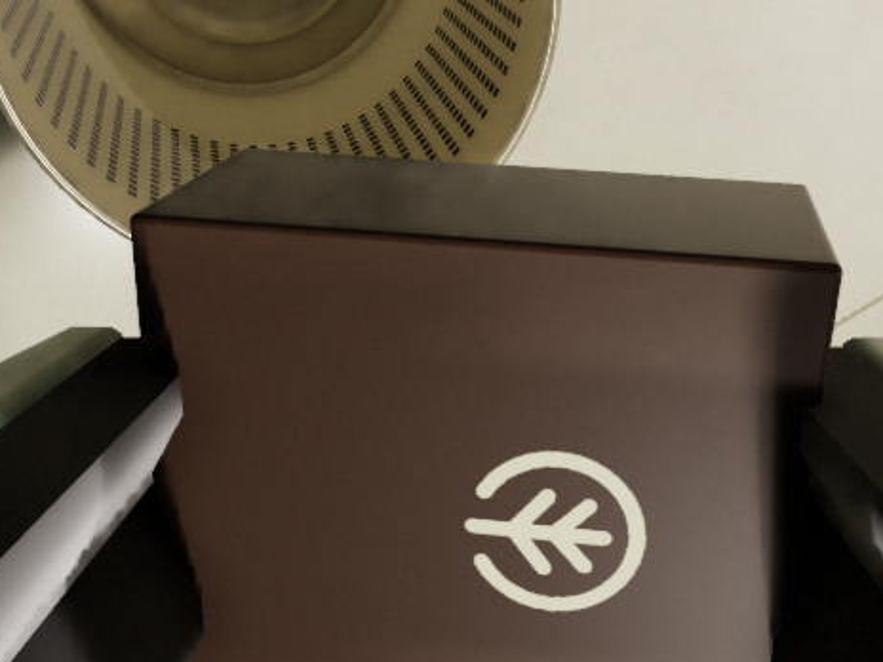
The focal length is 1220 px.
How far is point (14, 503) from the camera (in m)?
0.06
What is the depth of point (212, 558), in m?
0.09
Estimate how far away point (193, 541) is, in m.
0.09
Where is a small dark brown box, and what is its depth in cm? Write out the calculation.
Pixel: (453, 381)
Edges: (183, 414), (806, 489)
Size in the image = √((806 − 183)² + (489 − 414)²) = 627 px
True size ≈ 4.4 cm
Depth = focal length × true size ÷ size in the image = 1220 × 4.4 ÷ 627 = 8.6 cm
